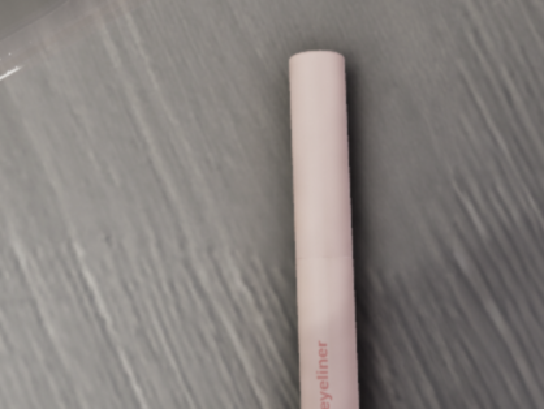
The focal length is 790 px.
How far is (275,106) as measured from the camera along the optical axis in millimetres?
180

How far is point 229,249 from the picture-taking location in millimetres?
177

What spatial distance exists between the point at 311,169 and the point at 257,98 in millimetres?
25

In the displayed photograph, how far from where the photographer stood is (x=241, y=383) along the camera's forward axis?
0.174 metres

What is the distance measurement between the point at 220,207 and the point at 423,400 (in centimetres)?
6.2

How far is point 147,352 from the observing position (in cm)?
17.6

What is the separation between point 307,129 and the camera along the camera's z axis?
0.167 metres

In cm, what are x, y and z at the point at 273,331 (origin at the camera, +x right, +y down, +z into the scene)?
(0.1, 2.8, 17.5)

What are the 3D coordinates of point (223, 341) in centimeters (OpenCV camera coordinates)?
(-1.1, 3.0, 17.5)

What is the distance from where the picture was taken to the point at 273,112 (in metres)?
0.180

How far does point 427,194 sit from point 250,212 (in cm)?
4.0

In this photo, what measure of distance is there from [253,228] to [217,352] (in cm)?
2.8

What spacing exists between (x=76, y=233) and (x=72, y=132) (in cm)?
2.3

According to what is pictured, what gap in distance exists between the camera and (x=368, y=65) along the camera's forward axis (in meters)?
0.180

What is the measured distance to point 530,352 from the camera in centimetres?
17.3

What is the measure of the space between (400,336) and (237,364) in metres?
0.036

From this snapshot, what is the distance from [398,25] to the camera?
18.0 centimetres

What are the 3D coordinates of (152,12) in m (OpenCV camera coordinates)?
(-0.027, -0.044, 0.183)
